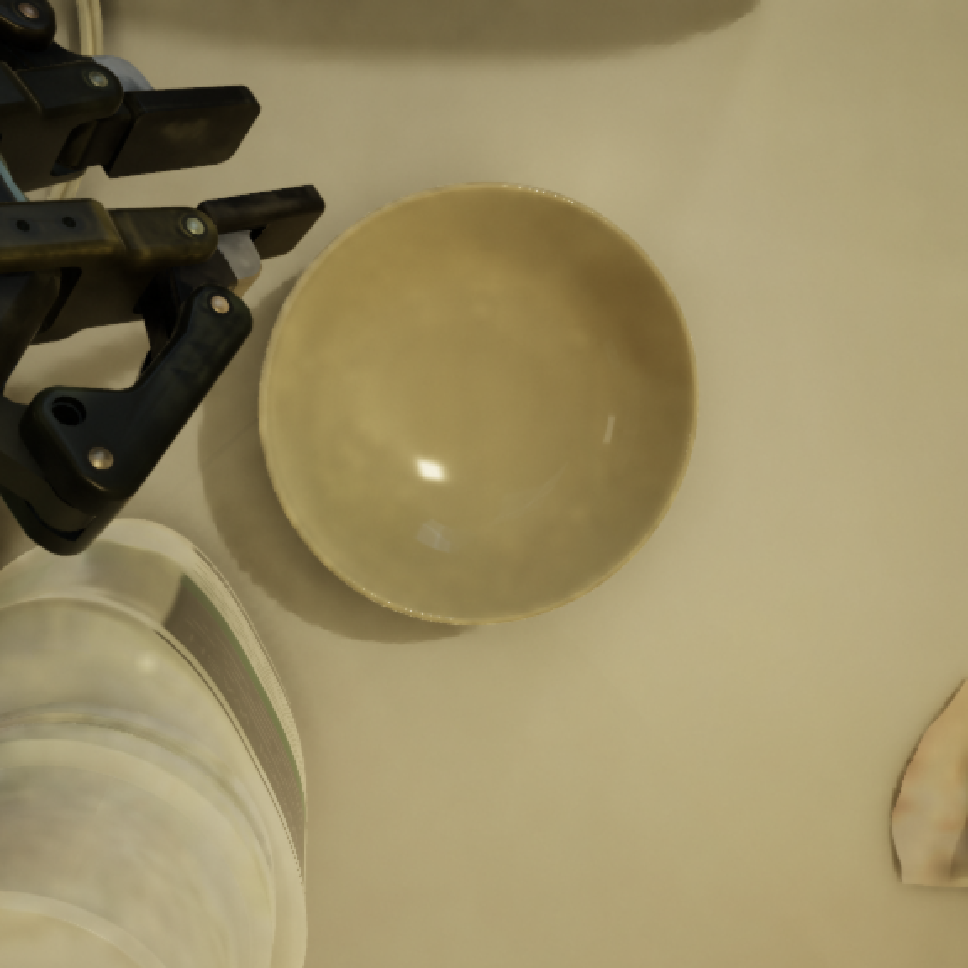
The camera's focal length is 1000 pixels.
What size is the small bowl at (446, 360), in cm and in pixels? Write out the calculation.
Real span ≈ 14.0 cm
Edge pixels: (478, 181), (478, 624)
Apparent span = 624 - 181 = 443 px
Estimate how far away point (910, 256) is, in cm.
39.4
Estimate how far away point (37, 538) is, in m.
0.185
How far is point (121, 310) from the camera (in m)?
0.214
